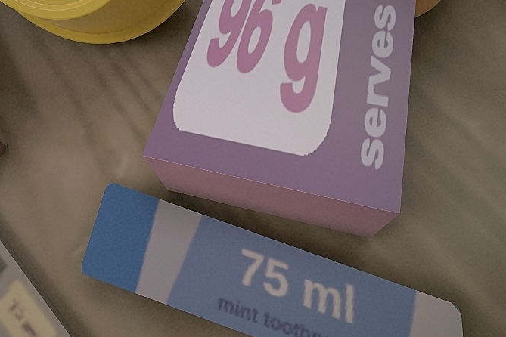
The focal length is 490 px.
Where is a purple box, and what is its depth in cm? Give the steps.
Location: (320, 87)
Opposite edges: (182, 55), (407, 108)
Apparent size = √((407 − 182)² + (108 − 55)²) = 231 px
Physical size ≈ 6.2 cm
Distance = focal length × physical size / apparent size = 490 × 6.2 / 231 = 13.2 cm
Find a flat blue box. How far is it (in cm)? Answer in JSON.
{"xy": [133, 241], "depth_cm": 14.9}
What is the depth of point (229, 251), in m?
0.144
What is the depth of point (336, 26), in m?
0.136
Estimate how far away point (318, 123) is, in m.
0.129
